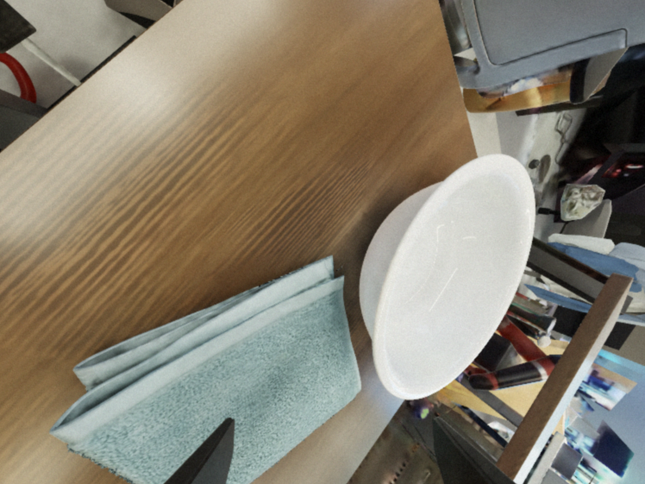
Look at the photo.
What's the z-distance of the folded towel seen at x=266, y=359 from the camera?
16.7 cm.
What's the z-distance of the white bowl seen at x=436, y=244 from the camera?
26.3 cm.
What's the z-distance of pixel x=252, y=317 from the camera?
14.8 cm.
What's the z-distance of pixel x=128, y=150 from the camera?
11.4 cm.
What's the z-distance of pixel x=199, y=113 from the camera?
12.4 cm.
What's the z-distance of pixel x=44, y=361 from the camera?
11.8 cm.
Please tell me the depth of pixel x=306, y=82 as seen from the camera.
14.9 cm.
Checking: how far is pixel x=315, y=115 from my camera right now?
15.7 cm.
